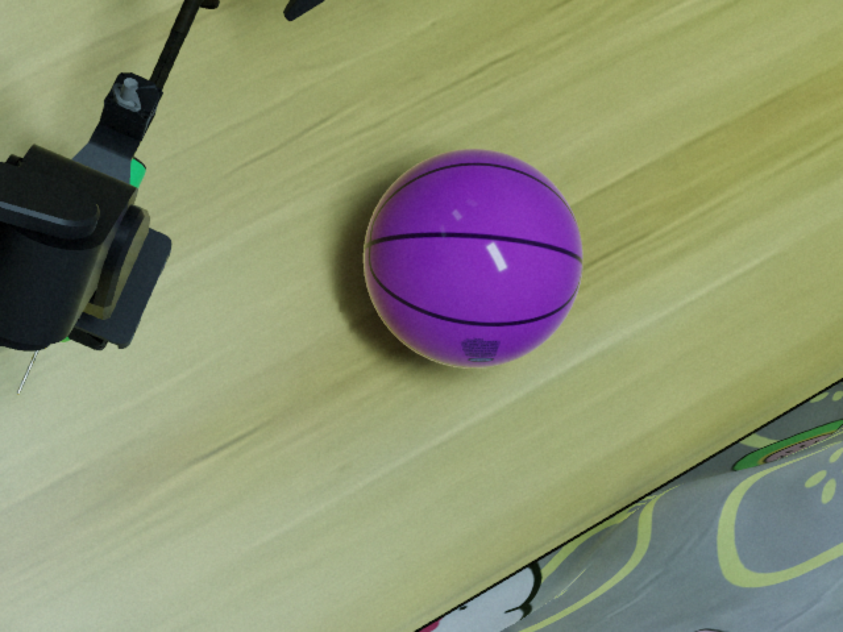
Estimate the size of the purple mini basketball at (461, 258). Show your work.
True span: about 13.0 cm
Edge pixels: (363, 258), (583, 258)
Span in pixels = 583 - 363 = 220 px
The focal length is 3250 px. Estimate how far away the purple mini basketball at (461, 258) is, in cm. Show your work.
Depth = focal length * true span / span in pixels = 3250 * 13.0 / 220 = 192.0 cm
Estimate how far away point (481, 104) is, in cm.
203.2
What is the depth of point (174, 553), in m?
1.925
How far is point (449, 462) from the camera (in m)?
2.001
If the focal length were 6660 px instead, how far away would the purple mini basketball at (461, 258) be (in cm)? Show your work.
Depth = focal length * true span / span in pixels = 6660 * 13.0 / 220 = 393.5 cm
